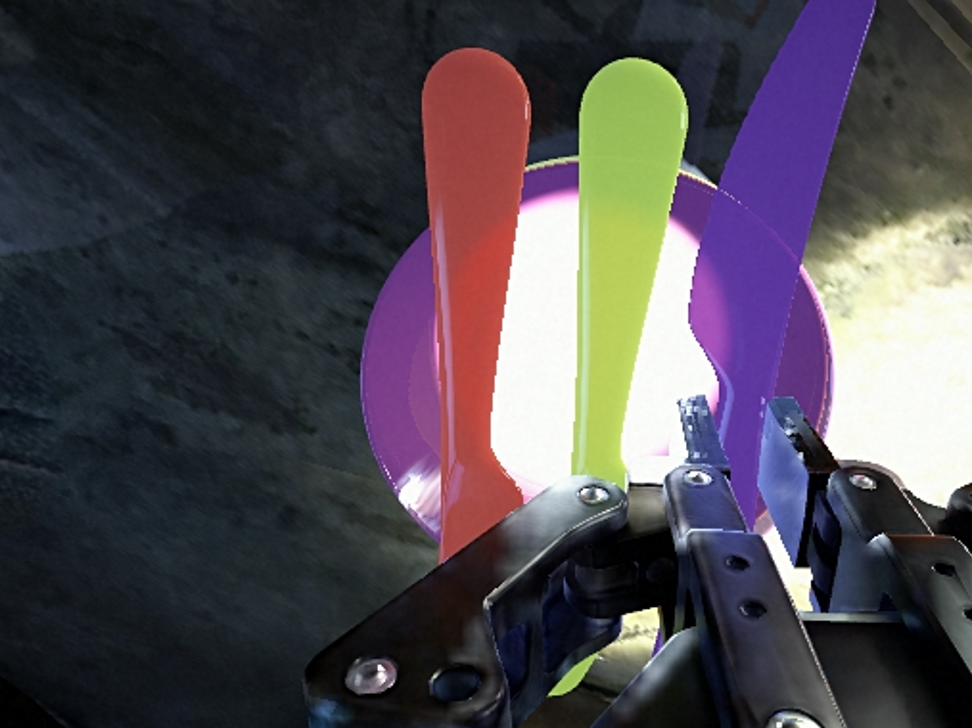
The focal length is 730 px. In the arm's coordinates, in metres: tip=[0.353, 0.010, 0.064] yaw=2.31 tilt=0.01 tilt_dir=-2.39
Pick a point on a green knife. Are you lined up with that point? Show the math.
Green knife: pixel (639, 117)
Where the gripper would land: (693, 346)
Gap right in the picture ~ -0.024 m
Gap up in the picture ~ 0.069 m
Picture right, in the arm's axes = (cos(yaw), sin(yaw)) = (cos(2.31), sin(2.31)) = (-0.674, 0.739)
Picture up, in the arm's axes = (-sin(yaw), cos(yaw)) = (-0.739, -0.674)
Move = gap right * picture right + gap up * picture up = -0.024 * (-0.674, 0.739) + 0.069 * (-0.739, -0.674) = (-0.035, -0.064) m
New position = tip + move = (0.353, 0.010) + (-0.035, -0.064) = (0.318, -0.054) m
Length of the move = sqrt((-0.035)**2 + (-0.064)**2) = 0.073 m
Lined up (within 0.02 m)? 0.073 >= 0.02, so no
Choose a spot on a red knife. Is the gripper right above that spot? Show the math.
Red knife: pixel (474, 221)
Where the gripper would land: (693, 346)
Gap right in the picture ~ -0.059 m
Gap up in the picture ~ 0.047 m
Picture right, in the arm's axes = (cos(yaw), sin(yaw)) = (cos(2.31), sin(2.31)) = (-0.674, 0.739)
Picture up, in the arm's axes = (-sin(yaw), cos(yaw)) = (-0.739, -0.674)
Move = gap right * picture right + gap up * picture up = -0.059 * (-0.674, 0.739) + 0.047 * (-0.739, -0.674) = (0.005, -0.075) m
New position = tip + move = (0.353, 0.010) + (0.005, -0.075) = (0.358, -0.065) m
Length of the move = sqrt(0.005**2 + (-0.075)**2) = 0.075 m
Lined up (within 0.02 m)? 0.075 >= 0.02, so no
